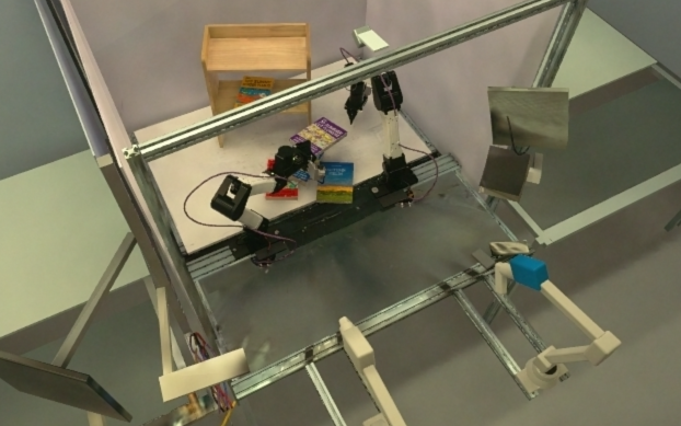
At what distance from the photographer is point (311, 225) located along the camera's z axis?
7.141 feet

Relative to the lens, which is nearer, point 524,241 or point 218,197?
point 218,197

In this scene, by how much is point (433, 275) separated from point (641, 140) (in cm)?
118.8

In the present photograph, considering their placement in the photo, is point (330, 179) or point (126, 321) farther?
point (330, 179)

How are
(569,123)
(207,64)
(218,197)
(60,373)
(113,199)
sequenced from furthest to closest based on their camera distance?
1. (569,123)
2. (113,199)
3. (207,64)
4. (218,197)
5. (60,373)

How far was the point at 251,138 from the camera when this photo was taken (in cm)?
243.2

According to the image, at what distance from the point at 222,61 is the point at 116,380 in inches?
46.97

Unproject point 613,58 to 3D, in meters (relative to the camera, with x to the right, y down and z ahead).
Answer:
(1.319, -0.747, 2.786)

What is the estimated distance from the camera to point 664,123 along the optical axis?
256.3 centimetres

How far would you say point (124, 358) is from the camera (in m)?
1.843

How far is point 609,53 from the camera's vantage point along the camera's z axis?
280.9 centimetres

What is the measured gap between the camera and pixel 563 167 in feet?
7.865

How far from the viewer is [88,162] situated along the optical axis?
7.576 feet

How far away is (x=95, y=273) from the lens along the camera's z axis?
200.8cm

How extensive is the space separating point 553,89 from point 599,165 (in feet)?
3.091

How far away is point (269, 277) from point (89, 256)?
27.18 inches

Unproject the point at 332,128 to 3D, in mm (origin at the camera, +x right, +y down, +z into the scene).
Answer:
(-34, -332, 2205)
